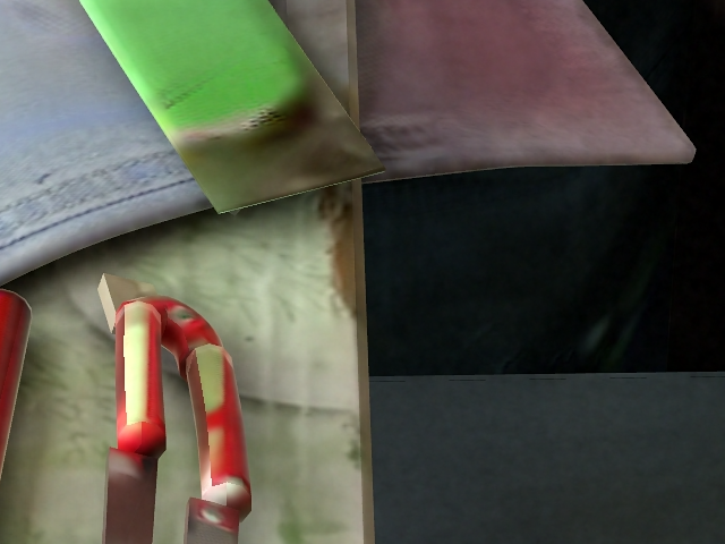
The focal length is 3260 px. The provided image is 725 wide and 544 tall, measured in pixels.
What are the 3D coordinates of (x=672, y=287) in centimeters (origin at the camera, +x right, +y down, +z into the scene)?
(12.4, 0.6, 130.1)

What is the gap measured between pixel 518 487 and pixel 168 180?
1.949 ft

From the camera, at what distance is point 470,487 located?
47.64 inches

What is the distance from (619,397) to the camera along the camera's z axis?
1.25 meters

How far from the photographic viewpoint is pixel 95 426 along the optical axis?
58.7cm

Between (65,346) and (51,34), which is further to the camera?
(51,34)

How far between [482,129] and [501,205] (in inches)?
23.04

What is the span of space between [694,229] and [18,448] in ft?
2.34

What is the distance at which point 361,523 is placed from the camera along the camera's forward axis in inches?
22.33

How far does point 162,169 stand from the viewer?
2.086ft

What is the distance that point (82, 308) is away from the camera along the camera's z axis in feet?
2.02

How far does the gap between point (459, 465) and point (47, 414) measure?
2.098 ft

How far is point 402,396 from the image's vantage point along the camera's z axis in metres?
1.25

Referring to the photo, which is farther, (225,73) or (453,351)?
(453,351)

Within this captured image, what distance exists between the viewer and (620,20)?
1232 millimetres

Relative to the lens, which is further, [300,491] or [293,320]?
[293,320]

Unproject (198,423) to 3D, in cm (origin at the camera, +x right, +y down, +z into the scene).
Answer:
(-2.8, 2.6, 56.5)
